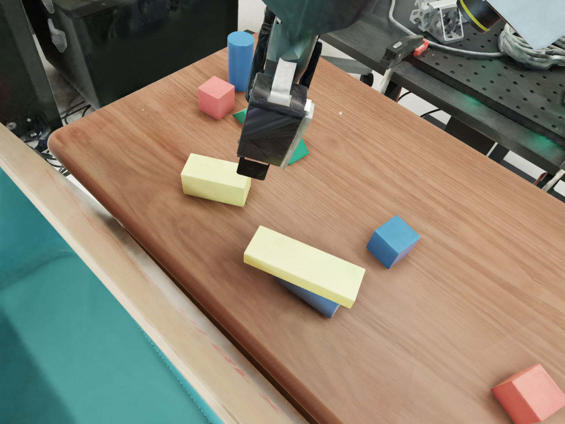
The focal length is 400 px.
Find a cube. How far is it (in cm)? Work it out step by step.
Location: (529, 385)
Edge pixels: (506, 412), (552, 380)
Size in pixels = sqrt((552 - 506)**2 + (412 - 380)**2) = 56 px
Physical size ~ 4.0 cm
Depth = focal length * physical size / size in pixels = 400 * 4.0 / 56 = 28.6 cm
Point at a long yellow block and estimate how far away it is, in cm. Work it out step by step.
Location: (326, 275)
Edge pixels: (250, 241), (358, 289)
Size in pixels = sqrt((358 - 250)**2 + (289 - 241)**2) = 118 px
Physical size ~ 9.0 cm
Depth = focal length * physical size / size in pixels = 400 * 9.0 / 118 = 30.5 cm
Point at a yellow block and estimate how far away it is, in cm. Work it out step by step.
Location: (201, 176)
Edge pixels: (181, 171), (249, 187)
Size in pixels = sqrt((249 - 181)**2 + (187 - 171)**2) = 70 px
Physical size ~ 6.4 cm
Depth = focal length * physical size / size in pixels = 400 * 6.4 / 70 = 36.6 cm
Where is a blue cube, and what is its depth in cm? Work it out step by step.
Location: (388, 248)
Edge pixels: (376, 257), (408, 225)
Size in pixels = sqrt((408 - 376)**2 + (257 - 225)**2) = 45 px
Physical size ~ 4.1 cm
Depth = focal length * physical size / size in pixels = 400 * 4.1 / 45 = 36.4 cm
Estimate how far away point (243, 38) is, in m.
0.442
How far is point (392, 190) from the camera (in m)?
0.414
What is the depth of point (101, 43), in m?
1.212
